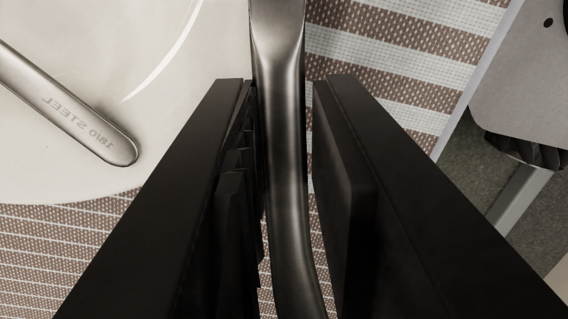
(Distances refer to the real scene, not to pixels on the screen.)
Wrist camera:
Straight-line distance, the spot at 49,188 to the spot at 137,31: 66 millimetres.
The spot at 439,80 has a depth from the camera of 141 millimetres.
The depth of the spot at 566,281 is 1212 millimetres.
The spot at 168,9 is at a depth of 107 millimetres.
